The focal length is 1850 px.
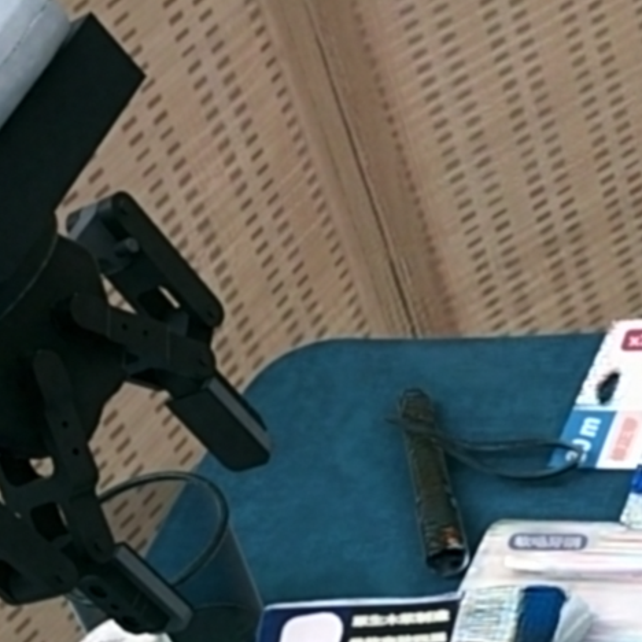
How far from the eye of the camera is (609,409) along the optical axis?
1001mm

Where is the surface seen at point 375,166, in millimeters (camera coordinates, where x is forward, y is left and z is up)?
(1372, -40, 113)

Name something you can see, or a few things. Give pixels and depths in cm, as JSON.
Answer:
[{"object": "dark flashlight", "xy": [446, 542], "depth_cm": 92.6}]

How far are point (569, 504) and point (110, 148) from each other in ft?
1.30

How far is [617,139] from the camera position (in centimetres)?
148.0

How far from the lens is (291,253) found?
133.1 centimetres

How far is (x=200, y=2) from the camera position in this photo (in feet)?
4.00

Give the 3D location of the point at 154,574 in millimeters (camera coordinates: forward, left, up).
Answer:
(602, 54, -82)

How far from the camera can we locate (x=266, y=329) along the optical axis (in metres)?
1.32

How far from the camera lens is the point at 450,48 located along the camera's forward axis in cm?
136.5

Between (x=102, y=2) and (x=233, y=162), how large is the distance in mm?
162

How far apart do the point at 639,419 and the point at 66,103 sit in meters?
0.53

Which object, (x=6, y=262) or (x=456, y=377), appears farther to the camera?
(x=456, y=377)

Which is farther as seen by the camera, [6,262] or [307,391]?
[307,391]

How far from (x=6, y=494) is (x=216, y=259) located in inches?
26.71

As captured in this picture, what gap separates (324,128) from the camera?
1.33 metres

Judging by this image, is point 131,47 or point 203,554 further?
point 131,47

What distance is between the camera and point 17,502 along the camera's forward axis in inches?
23.54
